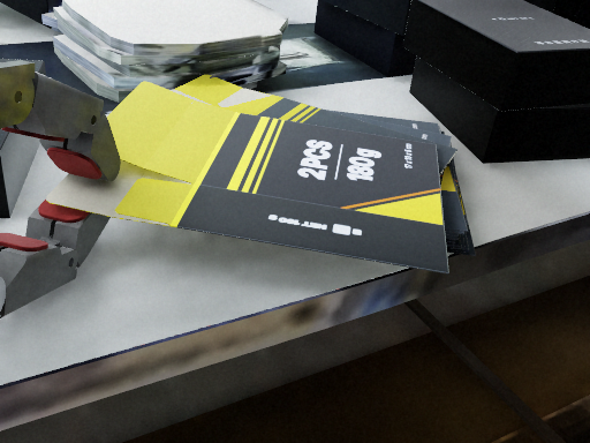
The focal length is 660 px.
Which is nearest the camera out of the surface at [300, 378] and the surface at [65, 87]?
Of the surface at [65, 87] and the surface at [300, 378], the one nearer the lens is the surface at [65, 87].
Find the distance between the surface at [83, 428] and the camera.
The camera sees the surface at [83, 428] at a depth of 4.0ft.
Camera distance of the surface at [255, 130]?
From the lens, the surface at [255, 130] is about 1.7ft away.
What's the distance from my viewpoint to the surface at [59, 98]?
The surface at [59, 98] sits 1.1ft from the camera.
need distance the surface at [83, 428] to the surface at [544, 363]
The segment joining the surface at [83, 428] and the surface at [544, 363] has a length of 3.3ft.
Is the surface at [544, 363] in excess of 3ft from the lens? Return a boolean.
True
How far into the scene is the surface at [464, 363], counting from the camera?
From the viewpoint of this photo, the surface at [464, 363] is 4.8ft away.
